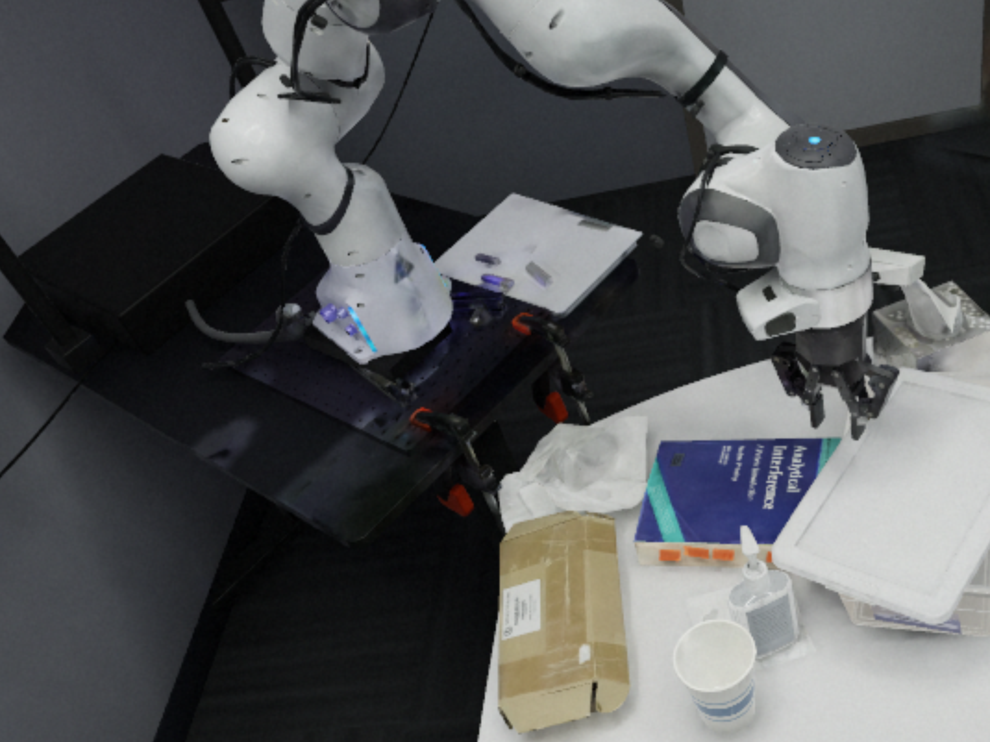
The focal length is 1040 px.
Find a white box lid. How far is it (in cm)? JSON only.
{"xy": [953, 476], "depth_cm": 115.9}
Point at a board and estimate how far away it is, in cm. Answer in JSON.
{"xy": [526, 263], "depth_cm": 158.5}
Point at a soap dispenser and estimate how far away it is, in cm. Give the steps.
Location: (765, 604)
Endpoints: (727, 604), (786, 575)
Size in pixels = √((786 - 727)² + (604 - 575)²) = 66 px
Physical size ≈ 7.2 cm
Distance from the camera = focal length · physical size / size in pixels = 1040 · 7.2 / 66 = 113.5 cm
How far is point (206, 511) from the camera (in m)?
2.442
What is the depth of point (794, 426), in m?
1.434
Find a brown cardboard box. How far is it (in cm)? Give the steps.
Location: (556, 572)
Endpoints: (499, 626), (623, 615)
Size in pixels = √((623 - 499)² + (626 - 615)²) = 124 px
Physical size ≈ 15.2 cm
Distance from the camera = focal length · physical size / size in pixels = 1040 · 15.2 / 124 = 127.5 cm
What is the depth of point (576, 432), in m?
1.530
